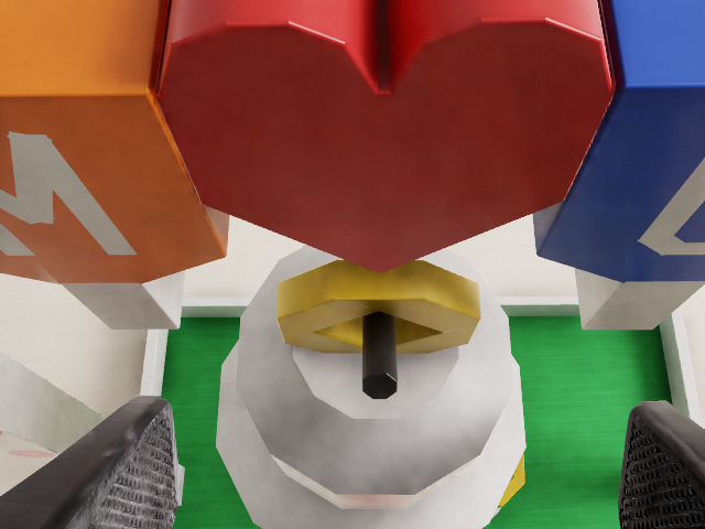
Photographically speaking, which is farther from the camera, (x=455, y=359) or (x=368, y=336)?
(x=455, y=359)

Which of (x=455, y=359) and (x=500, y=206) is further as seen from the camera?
(x=455, y=359)

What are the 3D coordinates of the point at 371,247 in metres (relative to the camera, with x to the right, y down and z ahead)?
(0.002, -0.002, 0.075)

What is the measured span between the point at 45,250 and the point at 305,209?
0.03 metres

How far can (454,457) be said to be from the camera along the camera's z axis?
0.13 m

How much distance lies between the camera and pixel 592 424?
32.2 cm

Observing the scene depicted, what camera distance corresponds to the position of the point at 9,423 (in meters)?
0.17

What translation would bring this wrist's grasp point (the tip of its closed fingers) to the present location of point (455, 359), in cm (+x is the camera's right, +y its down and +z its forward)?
(1.0, -1.4, 0.1)

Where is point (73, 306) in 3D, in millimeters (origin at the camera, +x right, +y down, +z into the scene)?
(-136, 21, 359)

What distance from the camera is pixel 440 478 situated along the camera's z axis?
12.6cm

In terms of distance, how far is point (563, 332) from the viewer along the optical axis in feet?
1.11

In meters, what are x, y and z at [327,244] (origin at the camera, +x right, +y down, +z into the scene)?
(-0.002, -0.002, 0.074)

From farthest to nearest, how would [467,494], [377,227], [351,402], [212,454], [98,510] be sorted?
[212,454]
[467,494]
[351,402]
[98,510]
[377,227]

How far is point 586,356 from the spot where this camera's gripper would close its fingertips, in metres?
0.23

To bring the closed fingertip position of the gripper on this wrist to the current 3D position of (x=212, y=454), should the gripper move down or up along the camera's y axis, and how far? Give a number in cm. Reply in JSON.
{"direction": "down", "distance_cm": 5.3}

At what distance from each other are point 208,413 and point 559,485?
0.15 metres

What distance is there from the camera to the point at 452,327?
0.11 metres

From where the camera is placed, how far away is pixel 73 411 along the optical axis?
201mm

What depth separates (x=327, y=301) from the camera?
101 millimetres

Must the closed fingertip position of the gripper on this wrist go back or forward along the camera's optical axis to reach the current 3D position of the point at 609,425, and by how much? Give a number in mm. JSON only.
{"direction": "forward", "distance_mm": 199}

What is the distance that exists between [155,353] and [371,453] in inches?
8.74

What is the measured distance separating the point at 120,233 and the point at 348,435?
6.2 cm

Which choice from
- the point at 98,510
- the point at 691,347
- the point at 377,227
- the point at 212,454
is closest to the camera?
the point at 377,227

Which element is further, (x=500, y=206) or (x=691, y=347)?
(x=691, y=347)

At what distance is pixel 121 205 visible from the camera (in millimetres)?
68

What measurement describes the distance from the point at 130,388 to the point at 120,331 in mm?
29

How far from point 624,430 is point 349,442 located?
236mm
